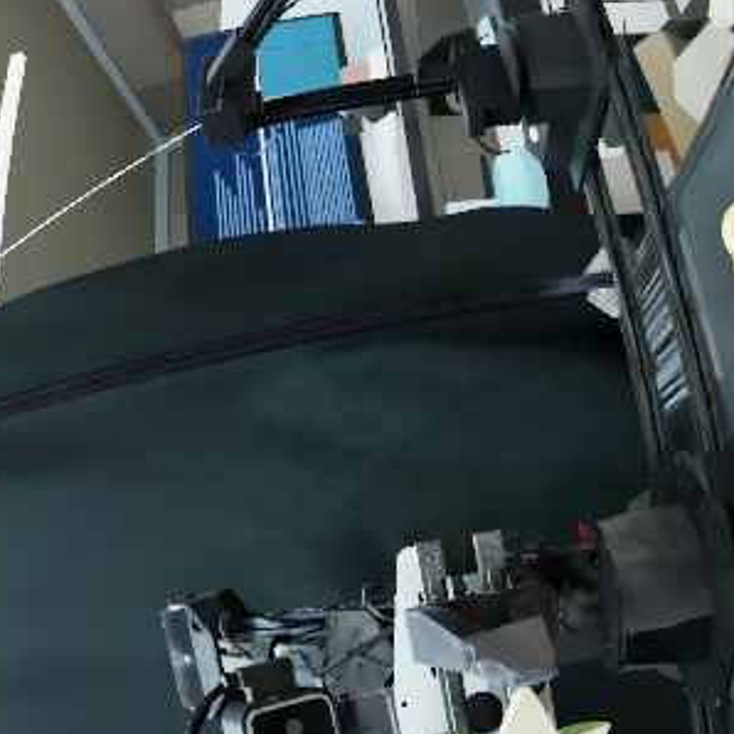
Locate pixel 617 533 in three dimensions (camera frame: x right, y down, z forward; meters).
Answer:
(0.187, 0.122, 0.527)

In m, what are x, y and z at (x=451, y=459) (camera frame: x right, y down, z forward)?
(0.088, 0.095, 0.761)

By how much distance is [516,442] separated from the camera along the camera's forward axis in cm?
77.0

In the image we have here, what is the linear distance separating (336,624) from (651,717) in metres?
0.442

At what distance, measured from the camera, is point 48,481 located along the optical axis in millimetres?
808

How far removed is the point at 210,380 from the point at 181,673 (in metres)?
0.342

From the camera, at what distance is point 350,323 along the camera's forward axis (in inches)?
30.63

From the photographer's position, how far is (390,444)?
2.506 feet

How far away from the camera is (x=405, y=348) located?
0.805 m

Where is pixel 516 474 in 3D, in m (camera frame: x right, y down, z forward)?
(0.156, 0.111, 0.764)

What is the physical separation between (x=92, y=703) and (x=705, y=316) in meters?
0.730

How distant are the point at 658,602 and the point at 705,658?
76mm

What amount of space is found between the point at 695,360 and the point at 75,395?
65.2cm

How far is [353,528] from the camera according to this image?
0.779 m

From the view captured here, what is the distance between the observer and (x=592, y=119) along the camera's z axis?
27.69 inches

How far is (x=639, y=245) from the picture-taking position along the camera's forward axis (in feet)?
2.328

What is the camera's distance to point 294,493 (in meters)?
0.774
